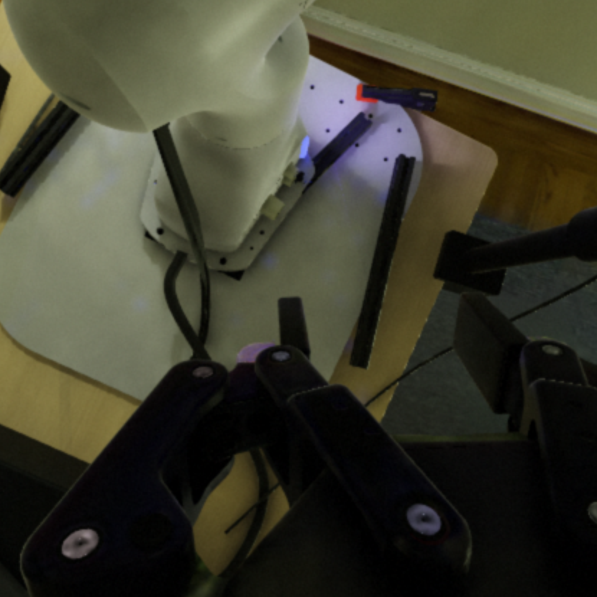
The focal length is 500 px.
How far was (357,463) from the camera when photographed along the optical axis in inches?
3.06

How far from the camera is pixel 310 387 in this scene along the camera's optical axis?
0.105 m

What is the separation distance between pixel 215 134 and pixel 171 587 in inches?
15.74

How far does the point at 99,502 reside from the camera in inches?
2.99

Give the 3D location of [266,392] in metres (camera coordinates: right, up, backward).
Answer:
(-0.007, -0.022, -0.114)

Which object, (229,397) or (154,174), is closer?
(229,397)

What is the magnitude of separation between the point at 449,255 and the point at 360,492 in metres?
0.570

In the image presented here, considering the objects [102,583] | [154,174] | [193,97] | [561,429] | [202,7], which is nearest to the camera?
[102,583]

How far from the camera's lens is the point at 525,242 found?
471 millimetres

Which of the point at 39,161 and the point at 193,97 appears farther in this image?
the point at 39,161

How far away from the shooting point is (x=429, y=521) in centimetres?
6.8

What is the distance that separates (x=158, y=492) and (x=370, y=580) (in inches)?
1.36

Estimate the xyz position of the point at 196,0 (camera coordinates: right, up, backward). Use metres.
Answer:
(-0.045, 0.129, -0.216)

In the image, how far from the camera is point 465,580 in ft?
0.223

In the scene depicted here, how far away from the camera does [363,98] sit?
0.611 m

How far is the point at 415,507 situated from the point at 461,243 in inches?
22.82

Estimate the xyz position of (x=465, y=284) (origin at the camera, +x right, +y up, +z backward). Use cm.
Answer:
(20.3, 1.7, -61.2)

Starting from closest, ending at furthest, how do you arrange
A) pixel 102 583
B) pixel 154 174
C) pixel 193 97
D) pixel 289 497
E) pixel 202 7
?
1. pixel 102 583
2. pixel 289 497
3. pixel 202 7
4. pixel 193 97
5. pixel 154 174

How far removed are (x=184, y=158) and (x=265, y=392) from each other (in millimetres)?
416

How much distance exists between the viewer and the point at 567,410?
9.1 cm

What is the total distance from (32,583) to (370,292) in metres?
0.541

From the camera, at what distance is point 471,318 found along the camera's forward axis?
0.151 m
